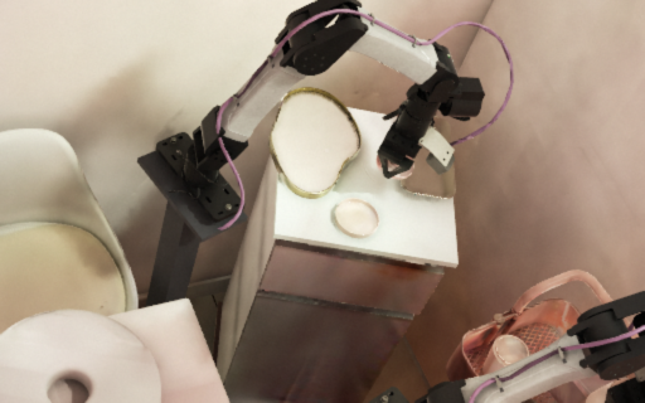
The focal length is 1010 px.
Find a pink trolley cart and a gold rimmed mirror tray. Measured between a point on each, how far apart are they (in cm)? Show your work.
Pink trolley cart: at (479, 345), depth ~ 203.6 cm
Gold rimmed mirror tray: at (305, 168), depth ~ 196.8 cm
Offset across the image ~ 50.1 cm
Depth offset = 203.6 - 196.8 = 6.8 cm
Straight-line distance = sqrt(offset across the image**2 + depth offset**2) = sqrt(50.1**2 + 6.8**2) = 50.6 cm
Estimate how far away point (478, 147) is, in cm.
235.5
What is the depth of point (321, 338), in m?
2.17
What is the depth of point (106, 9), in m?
1.79
